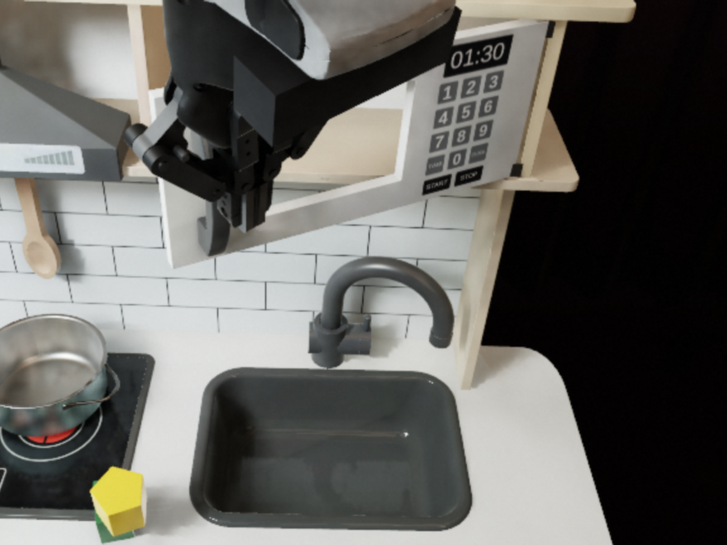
Measured from the camera, the pot located at (48, 387) is 77.1 cm away.
A straight line from the yellow block located at (124, 509) to the tap spout located at (335, 310) would be 27.7 cm long.
Weighing the wooden spoon located at (46, 251) against the yellow block located at (124, 509) for camera distance, the nearer is the yellow block.
Given the spot at pixel (550, 347) and the tap spout located at (335, 310), the farther one from the lens is the spot at pixel (550, 347).
The spot at pixel (484, 524) is at a depth of 69.9 cm.
The camera is separated from the spot at pixel (615, 505) by 138.8 cm.
